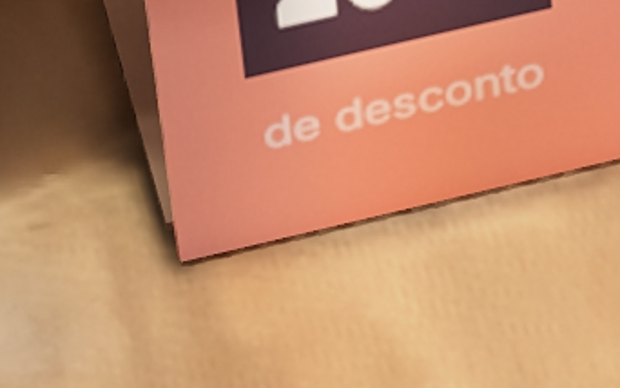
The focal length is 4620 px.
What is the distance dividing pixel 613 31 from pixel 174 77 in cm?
9.2

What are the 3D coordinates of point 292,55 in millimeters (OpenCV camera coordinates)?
(-3, -28, 926)

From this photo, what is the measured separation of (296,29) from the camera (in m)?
0.923

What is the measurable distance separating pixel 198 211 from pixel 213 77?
3.3 cm

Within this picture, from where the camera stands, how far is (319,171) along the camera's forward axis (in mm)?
945

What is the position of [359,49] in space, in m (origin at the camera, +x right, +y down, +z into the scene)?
(0.010, -0.029, 0.930)

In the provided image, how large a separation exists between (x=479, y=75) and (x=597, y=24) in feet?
0.086

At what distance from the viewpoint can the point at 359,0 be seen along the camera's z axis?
3.028ft

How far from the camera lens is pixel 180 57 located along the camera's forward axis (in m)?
0.919

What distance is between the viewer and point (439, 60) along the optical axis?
93.7cm

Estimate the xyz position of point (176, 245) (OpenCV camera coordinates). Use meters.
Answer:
(-0.027, 0.011, 0.949)

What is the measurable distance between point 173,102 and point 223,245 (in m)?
0.039

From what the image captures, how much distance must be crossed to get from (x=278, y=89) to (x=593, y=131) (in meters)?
0.071

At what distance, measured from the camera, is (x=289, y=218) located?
3.115ft

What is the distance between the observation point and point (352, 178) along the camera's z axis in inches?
37.33

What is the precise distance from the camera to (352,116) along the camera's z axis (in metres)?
0.939

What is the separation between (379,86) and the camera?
0.936 m
